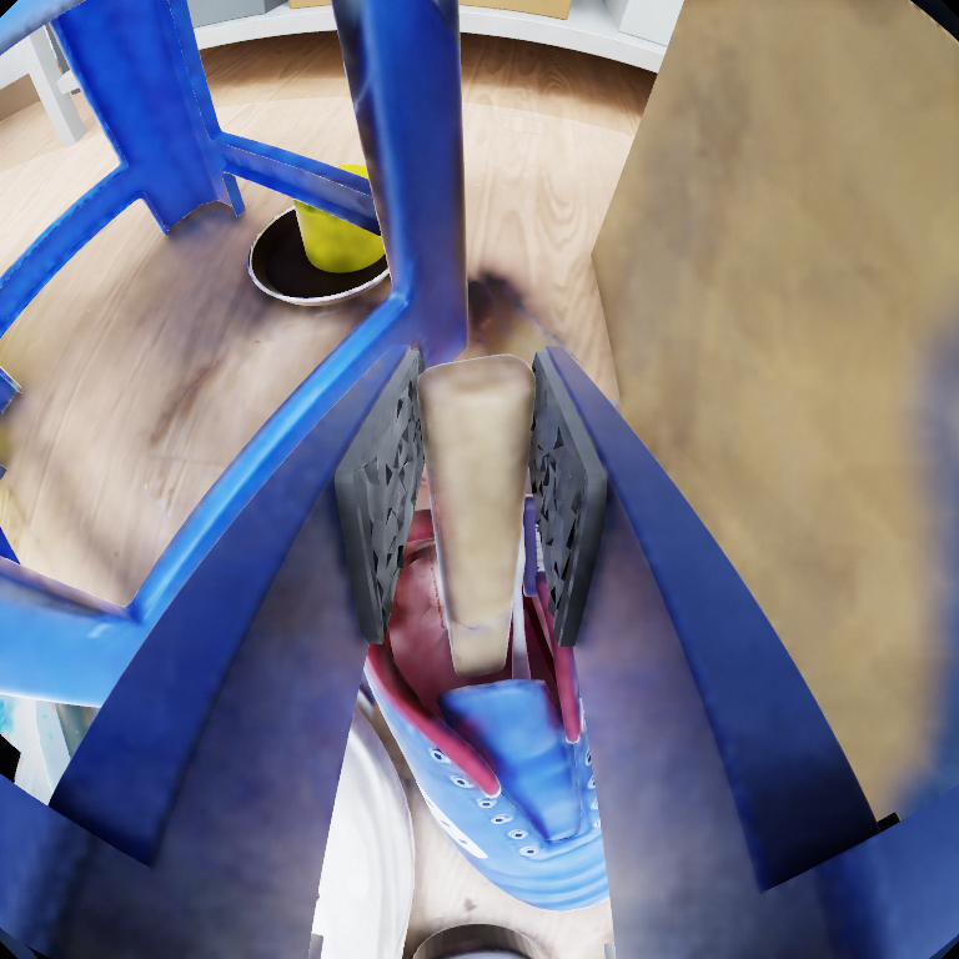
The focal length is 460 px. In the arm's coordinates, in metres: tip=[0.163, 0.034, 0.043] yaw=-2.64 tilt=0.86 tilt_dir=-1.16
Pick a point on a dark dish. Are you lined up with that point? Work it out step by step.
Dark dish: at (280, 266)
Where the gripper would land if lowered vertically: (454, 511)
Offset right in the image: about -0.126 m
Offset up in the image: about 0.182 m
Image right, in the arm's axes = (cos(yaw), sin(yaw)) = (cos(-2.64), sin(-2.64)) = (-0.877, -0.481)
Image up, in the arm's axes = (-sin(yaw), cos(yaw)) = (0.481, -0.877)
Move = offset right * image right + offset up * image up = -0.126 * (-0.877, -0.481) + 0.182 * (0.481, -0.877) = (0.198, -0.099) m
New position = tip + move = (0.163, 0.034) + (0.198, -0.099) = (0.361, -0.065) m
Length of the move = sqrt(0.198^2 + (-0.099)^2) = 0.221 m
Lined up (within 0.02 m)? 0.221 >= 0.02, so no
